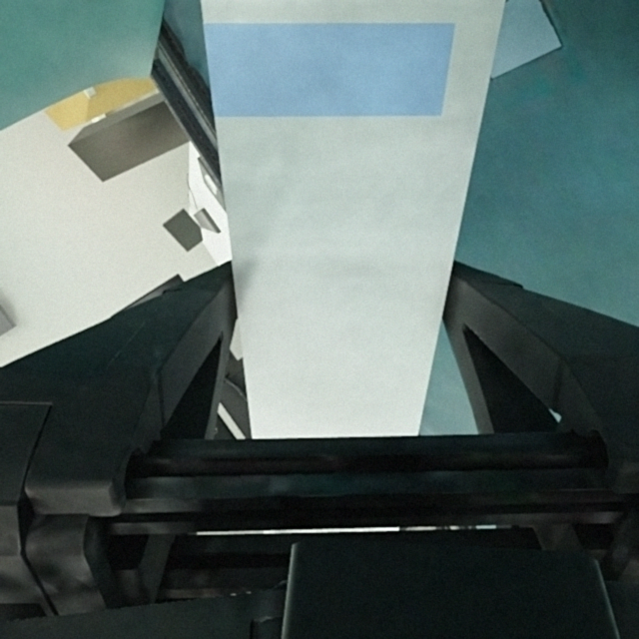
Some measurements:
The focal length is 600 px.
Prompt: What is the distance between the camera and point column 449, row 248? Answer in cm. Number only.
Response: 14.0

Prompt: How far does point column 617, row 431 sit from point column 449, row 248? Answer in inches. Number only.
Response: 2.6

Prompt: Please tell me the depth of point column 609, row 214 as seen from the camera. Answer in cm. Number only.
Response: 20.2

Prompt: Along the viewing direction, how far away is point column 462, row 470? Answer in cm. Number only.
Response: 9.0

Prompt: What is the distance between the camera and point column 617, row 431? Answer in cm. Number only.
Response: 8.2

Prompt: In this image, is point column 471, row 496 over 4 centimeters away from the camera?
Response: Yes.

